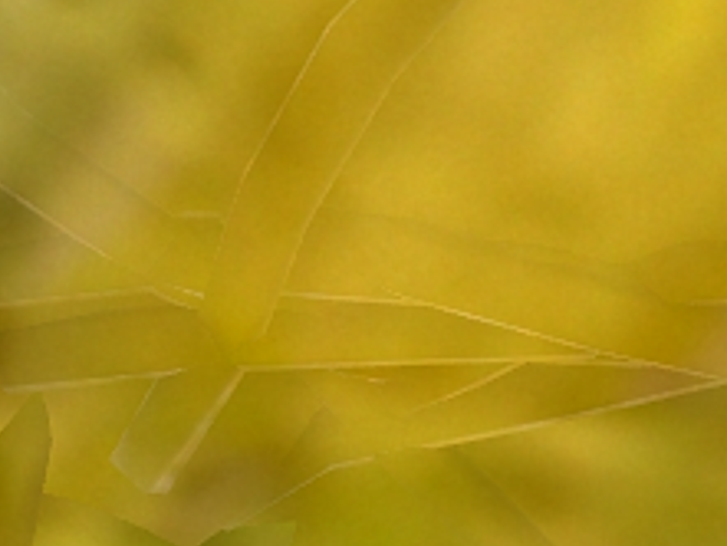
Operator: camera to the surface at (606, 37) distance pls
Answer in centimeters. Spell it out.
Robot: eight centimetres
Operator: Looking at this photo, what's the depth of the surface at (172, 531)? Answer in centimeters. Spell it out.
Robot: ten centimetres
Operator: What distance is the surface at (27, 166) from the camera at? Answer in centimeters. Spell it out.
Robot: nine centimetres
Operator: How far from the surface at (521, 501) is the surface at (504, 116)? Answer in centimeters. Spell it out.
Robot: two centimetres
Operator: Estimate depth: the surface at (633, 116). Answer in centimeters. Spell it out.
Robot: eight centimetres
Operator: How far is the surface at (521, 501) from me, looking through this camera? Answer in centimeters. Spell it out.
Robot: ten centimetres
